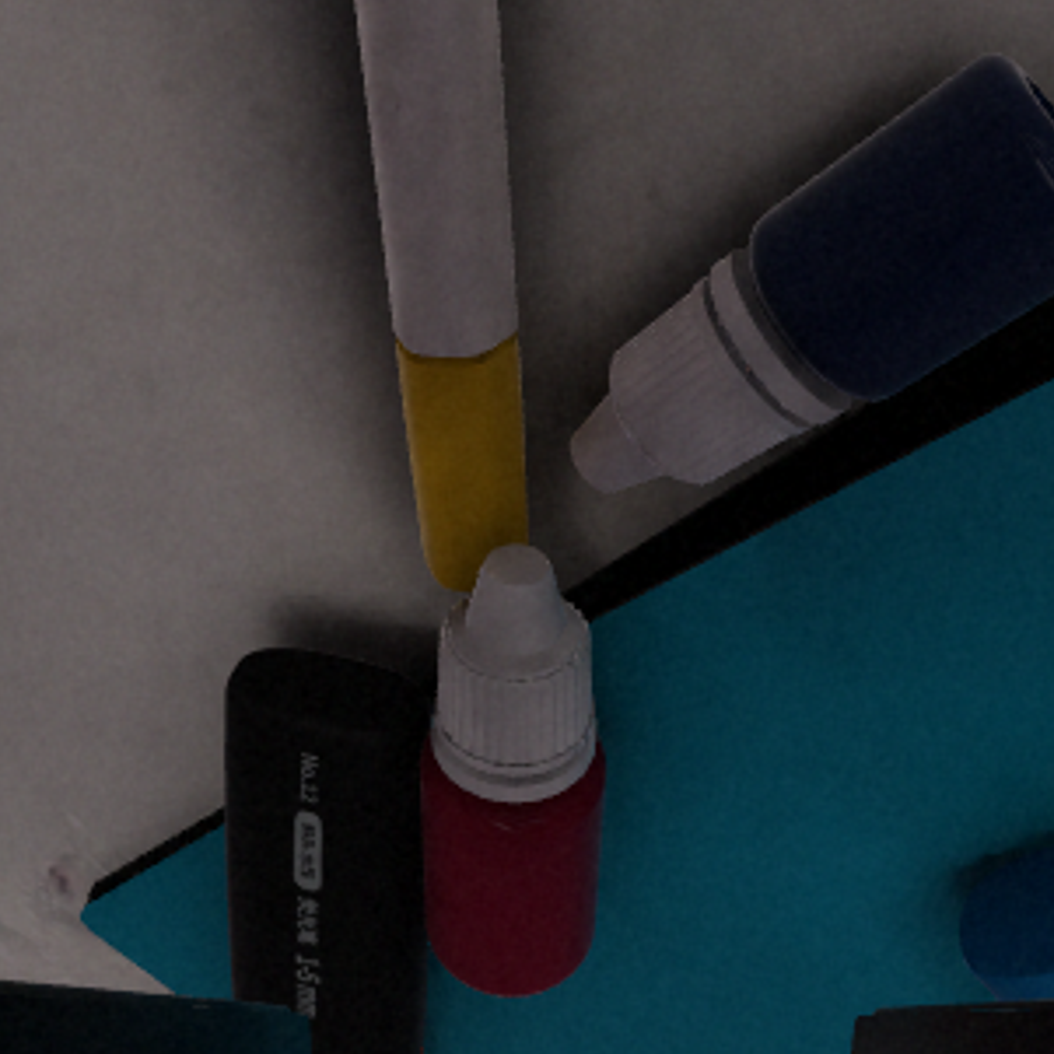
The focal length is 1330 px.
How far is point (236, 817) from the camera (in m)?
0.161
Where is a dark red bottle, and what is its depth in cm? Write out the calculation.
Pixel: (484, 863)
Edge pixels: (424, 847), (601, 847)
Apparent span = 601 - 424 = 177 px
Real span ≈ 2.0 cm
Depth = focal length × real span / apparent span = 1330 × 2.0 / 177 = 15.0 cm
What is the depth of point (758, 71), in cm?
12.4
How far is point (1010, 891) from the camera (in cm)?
14.9
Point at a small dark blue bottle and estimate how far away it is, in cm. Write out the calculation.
Pixel: (954, 257)
Edge pixels: (833, 162), (967, 350)
Apparent span = √((967 - 833)² + (350 - 162)²) = 231 px
Real span ≈ 2.0 cm
Depth = focal length × real span / apparent span = 1330 × 2.0 / 231 = 11.5 cm
